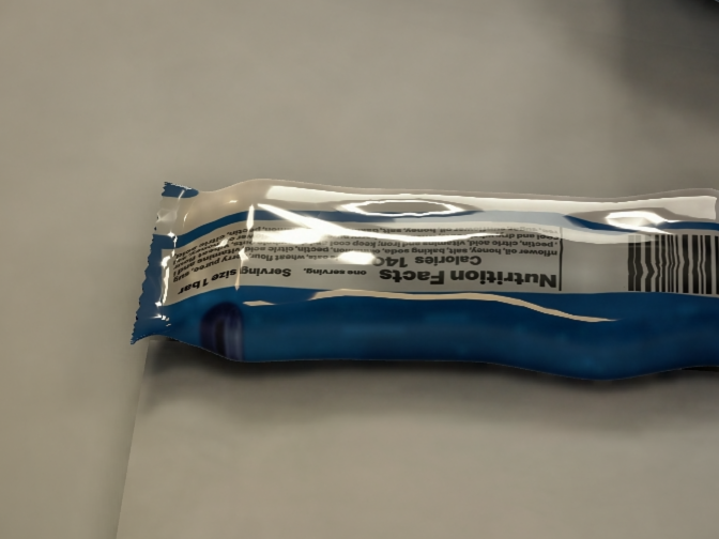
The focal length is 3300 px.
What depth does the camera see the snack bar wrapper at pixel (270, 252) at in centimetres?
59.3 centimetres

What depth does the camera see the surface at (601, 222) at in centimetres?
60.2 centimetres

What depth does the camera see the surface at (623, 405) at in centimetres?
57.9 centimetres

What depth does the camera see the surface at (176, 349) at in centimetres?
59.3 centimetres

